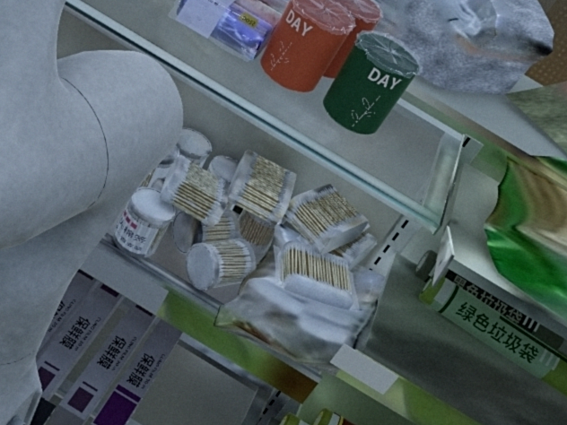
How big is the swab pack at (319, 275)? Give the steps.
Actual size ≈ 11.7 cm
Opposite edges: (274, 259), (355, 288)
Size in pixels = √((355 − 274)² + (288 − 259)²) = 86 px
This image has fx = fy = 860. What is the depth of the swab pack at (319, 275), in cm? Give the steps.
Distance from the camera = focal length × actual size / size in pixels = 860 × 11.7 / 86 = 117.0 cm
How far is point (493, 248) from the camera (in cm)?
96.1
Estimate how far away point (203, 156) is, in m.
1.185
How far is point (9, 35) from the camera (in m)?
0.538
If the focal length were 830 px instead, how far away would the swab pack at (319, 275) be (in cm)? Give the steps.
Distance from the camera = focal length × actual size / size in pixels = 830 × 11.7 / 86 = 112.9 cm
